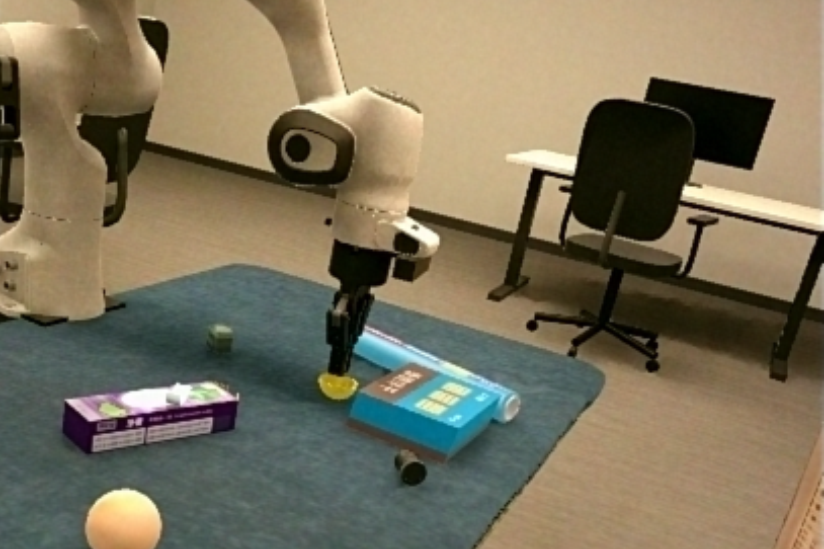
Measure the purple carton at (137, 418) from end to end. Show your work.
Real size ~ 19.4 cm
Edges: (62, 428), (236, 406)
Size in the image = sqrt((236 - 62)**2 + (428 - 406)**2) = 175 px
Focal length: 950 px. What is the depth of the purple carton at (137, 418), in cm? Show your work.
Distance from the camera = focal length * real size / size in the image = 950 * 19.4 / 175 = 105.3 cm
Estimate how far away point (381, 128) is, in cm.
107.6
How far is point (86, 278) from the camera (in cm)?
134.5
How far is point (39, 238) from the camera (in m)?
1.308
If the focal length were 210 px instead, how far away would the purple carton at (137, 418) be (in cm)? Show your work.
Distance from the camera = focal length * real size / size in the image = 210 * 19.4 / 175 = 23.3 cm
